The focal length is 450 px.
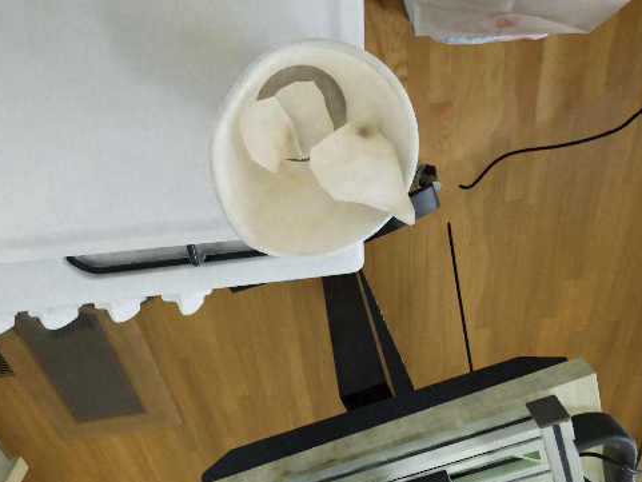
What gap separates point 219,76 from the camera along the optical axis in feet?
0.911

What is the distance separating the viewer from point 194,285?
38.5cm

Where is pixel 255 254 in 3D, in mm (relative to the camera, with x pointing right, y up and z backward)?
(-59, -14, -375)

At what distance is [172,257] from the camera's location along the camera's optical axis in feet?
1.245

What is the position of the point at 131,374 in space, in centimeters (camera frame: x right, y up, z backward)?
(-71.7, -50.3, -158.6)

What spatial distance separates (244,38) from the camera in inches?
10.65

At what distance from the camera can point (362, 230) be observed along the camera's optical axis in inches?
8.25

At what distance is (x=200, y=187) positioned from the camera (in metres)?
0.305

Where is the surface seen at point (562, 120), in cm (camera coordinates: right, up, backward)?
(64.4, 31.5, -132.0)

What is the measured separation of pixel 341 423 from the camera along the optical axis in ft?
2.212

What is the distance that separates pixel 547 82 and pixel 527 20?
0.760 meters

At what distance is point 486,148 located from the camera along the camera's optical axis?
1.335m

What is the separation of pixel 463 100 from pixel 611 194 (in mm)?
567

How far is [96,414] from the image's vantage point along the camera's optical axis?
65.42 inches

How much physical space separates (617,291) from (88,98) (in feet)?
5.814
